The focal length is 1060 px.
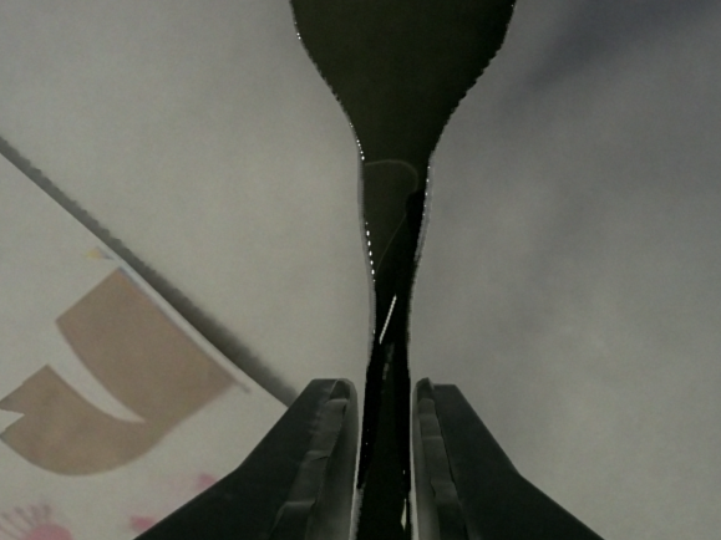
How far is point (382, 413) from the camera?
13.9 cm

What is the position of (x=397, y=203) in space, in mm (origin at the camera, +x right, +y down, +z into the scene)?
(4, -8, 125)

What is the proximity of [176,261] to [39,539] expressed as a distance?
8.3 cm

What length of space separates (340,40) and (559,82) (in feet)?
0.22

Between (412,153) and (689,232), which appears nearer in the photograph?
(412,153)

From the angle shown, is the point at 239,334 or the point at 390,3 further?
the point at 239,334

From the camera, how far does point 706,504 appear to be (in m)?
0.23

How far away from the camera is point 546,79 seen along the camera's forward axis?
175 mm

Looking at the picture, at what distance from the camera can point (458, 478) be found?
10.5cm

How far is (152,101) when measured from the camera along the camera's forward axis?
0.18m

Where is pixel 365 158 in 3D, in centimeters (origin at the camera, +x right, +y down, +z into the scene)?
(0.1, -1.3, 12.3)

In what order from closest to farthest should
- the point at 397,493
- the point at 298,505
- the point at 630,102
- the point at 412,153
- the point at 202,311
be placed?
the point at 298,505 < the point at 412,153 < the point at 397,493 < the point at 630,102 < the point at 202,311

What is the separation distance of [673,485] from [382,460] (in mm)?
104

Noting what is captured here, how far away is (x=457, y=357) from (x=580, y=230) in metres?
0.04

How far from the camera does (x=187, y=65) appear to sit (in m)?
0.18

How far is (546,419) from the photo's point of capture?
216 millimetres

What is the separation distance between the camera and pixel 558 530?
92mm
